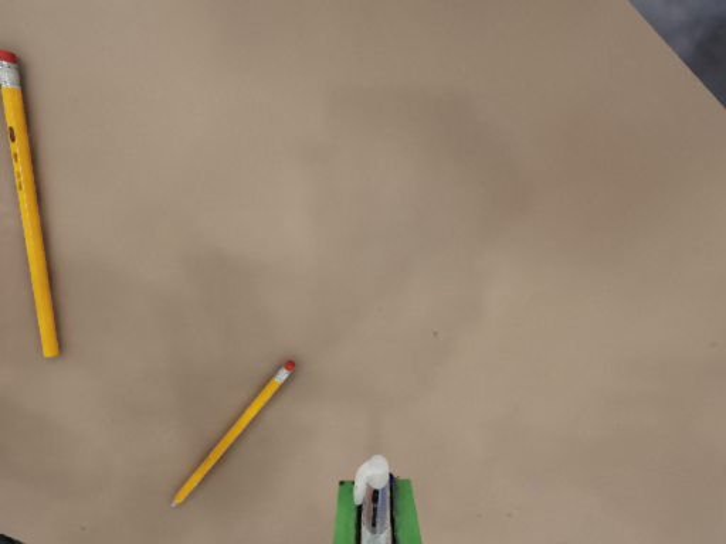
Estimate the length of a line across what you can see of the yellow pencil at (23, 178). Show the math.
Real size ≈ 18.4 cm
Edges: (5, 51), (49, 356)
Apparent size = √((49 - 5)² + (356 - 51)²) = 308 px
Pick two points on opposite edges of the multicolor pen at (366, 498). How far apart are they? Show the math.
Real size ≈ 1.2 cm
Edges: (354, 497), (388, 501)
Apparent size = √((388 - 354)² + (501 - 497)²) = 34 px
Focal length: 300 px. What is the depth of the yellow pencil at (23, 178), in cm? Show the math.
Depth = focal length × real size / apparent size = 300 × 18.4 / 308 = 17.9 cm
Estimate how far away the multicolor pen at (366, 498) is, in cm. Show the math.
Depth = focal length × real size / apparent size = 300 × 1.2 / 34 = 10.6 cm
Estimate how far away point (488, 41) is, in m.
0.161
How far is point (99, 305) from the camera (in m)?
0.207
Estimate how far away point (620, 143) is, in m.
0.176
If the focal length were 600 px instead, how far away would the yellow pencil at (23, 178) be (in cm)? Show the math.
Depth = focal length × real size / apparent size = 600 × 18.4 / 308 = 35.8 cm
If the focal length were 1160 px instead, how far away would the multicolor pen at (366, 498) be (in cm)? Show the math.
Depth = focal length × real size / apparent size = 1160 × 1.2 / 34 = 40.9 cm
